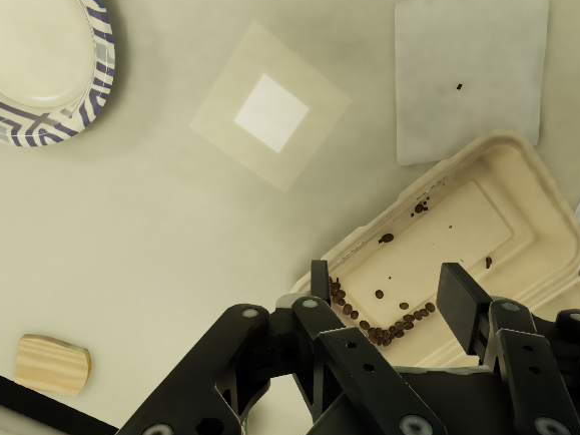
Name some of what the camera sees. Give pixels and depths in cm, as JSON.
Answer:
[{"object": "white sheet", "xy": [447, 44], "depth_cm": 31.9}, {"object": "small tan block", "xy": [48, 372], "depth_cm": 40.6}]

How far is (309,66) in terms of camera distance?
0.327 meters

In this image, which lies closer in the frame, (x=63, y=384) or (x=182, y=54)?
(x=182, y=54)

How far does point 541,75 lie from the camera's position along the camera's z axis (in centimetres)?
32.4

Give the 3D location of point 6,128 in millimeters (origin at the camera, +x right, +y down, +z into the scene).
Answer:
(-210, -64, 309)

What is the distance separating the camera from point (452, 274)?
150mm

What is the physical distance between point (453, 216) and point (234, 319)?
298mm

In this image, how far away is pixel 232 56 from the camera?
1.067 ft

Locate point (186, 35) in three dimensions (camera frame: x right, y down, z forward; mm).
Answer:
(-79, -141, 321)

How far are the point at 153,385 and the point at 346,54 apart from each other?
1.254 feet

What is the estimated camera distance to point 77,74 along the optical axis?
1.078 ft

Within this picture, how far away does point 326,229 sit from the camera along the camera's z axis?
0.368 m

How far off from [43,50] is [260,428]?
0.422 meters

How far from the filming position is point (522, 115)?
1.094 feet

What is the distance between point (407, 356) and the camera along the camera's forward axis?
0.382m

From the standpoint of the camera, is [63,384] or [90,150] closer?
[90,150]

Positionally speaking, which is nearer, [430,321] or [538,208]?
[538,208]

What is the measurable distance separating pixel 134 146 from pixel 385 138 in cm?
21.6
